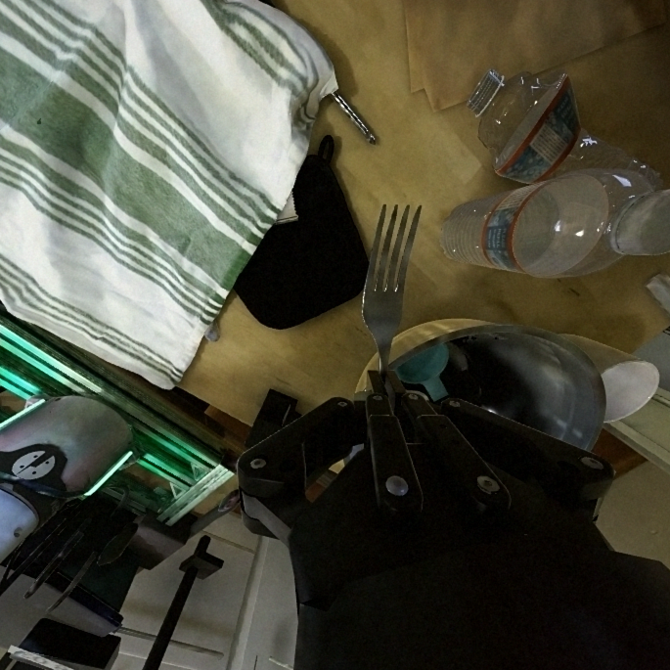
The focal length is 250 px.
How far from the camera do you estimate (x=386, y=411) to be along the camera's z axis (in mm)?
108

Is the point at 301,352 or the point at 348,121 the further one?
the point at 301,352

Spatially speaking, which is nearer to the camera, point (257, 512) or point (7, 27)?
point (257, 512)

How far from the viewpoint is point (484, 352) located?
13.08 inches

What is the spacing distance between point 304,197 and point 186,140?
114 millimetres

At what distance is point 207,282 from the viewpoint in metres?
0.303

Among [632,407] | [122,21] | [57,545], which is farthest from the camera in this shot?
[57,545]

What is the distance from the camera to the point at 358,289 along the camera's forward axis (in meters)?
0.310

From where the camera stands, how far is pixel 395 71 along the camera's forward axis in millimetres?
250

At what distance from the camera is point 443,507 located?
65 mm

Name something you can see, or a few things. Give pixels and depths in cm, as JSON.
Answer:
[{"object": "metal fork", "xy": [387, 317], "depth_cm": 16.1}, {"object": "water bottle", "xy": [564, 236], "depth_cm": 14.1}]

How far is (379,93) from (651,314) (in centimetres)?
45.0

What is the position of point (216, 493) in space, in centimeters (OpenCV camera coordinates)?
(-27.6, 37.2, 56.0)

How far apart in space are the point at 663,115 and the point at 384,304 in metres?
0.379

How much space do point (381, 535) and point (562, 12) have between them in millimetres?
424

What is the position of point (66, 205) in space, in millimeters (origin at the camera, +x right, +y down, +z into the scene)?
(-288, -137, 279)

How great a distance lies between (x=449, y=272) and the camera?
314 millimetres

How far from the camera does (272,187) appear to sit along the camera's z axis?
25.7cm
